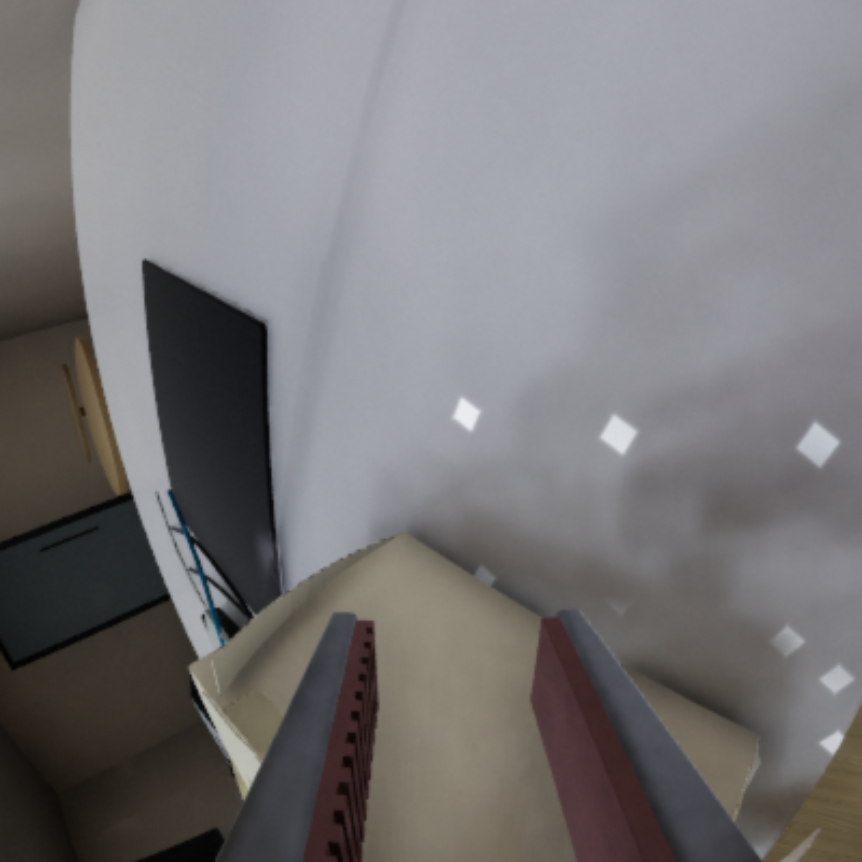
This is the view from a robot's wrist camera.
the spot at (509, 610) L-R distance from jaws	right 1.9 centimetres
the spot at (190, 462) horizontal offset from tool tip	left 16.4 centimetres
the spot at (477, 729) offset from fingertips	right 0.6 centimetres, then down 2.9 centimetres, then forward 1.4 centimetres
end effector to the spot at (190, 462) axial	23.3 centimetres
